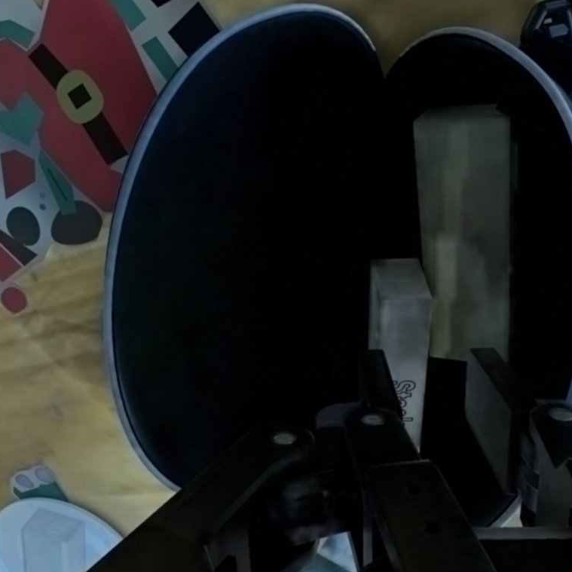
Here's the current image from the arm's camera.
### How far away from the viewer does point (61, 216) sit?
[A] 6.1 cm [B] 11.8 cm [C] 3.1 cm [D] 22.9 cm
D

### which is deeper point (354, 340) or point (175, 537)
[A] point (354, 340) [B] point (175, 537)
A

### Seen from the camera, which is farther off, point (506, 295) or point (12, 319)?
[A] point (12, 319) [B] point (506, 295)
A

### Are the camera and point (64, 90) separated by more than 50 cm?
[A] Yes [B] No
B

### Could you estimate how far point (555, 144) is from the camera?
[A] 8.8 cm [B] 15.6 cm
B

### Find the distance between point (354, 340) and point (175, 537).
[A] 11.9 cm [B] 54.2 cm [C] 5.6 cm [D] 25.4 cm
A

